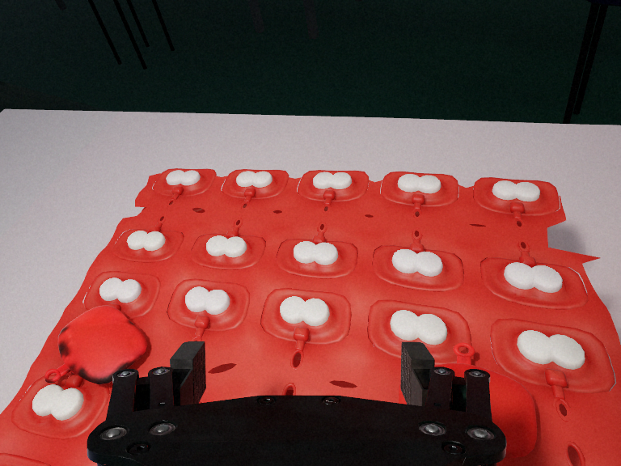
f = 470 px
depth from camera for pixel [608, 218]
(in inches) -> About 14.8in from the camera.
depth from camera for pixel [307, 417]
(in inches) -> About 4.3in from the camera.
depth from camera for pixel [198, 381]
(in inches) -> About 6.4in from the camera.
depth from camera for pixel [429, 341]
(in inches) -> About 8.8in from the camera.
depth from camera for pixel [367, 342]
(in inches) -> About 9.1in from the camera.
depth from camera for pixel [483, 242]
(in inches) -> About 10.6in from the camera.
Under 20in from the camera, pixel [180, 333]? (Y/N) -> Y.
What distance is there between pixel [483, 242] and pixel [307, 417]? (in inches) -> The distance is about 7.5in.
